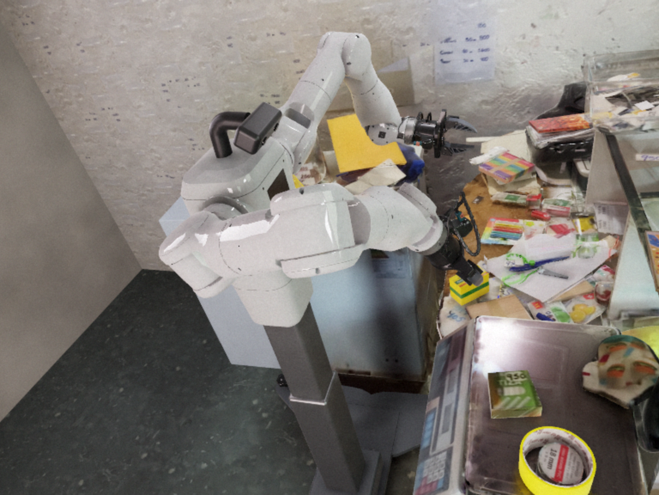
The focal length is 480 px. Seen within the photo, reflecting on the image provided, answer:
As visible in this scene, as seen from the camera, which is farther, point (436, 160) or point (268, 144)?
point (436, 160)

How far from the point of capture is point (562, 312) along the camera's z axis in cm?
99.8

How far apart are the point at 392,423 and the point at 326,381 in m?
0.66

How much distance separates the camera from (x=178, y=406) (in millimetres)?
2209

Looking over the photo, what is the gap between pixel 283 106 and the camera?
1.12 meters

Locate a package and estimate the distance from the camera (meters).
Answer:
(511, 168), 1.423 meters

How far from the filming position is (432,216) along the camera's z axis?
92.2 cm

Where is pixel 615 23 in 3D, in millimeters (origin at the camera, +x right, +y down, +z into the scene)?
(913, -714, 1565)

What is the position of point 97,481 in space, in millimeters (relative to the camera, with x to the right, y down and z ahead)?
(-962, 968, 1981)

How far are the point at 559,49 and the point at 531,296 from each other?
3.403ft

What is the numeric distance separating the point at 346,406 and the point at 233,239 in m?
0.95

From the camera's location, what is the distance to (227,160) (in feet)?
3.03

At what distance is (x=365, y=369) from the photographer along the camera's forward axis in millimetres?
2088

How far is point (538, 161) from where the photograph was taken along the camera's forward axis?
1.42 metres

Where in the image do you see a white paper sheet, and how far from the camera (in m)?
[547, 245], 1.173 m

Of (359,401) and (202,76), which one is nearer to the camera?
(359,401)

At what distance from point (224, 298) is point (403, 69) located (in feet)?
3.82

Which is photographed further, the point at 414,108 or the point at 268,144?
the point at 414,108

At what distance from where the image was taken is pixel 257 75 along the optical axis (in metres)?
2.02
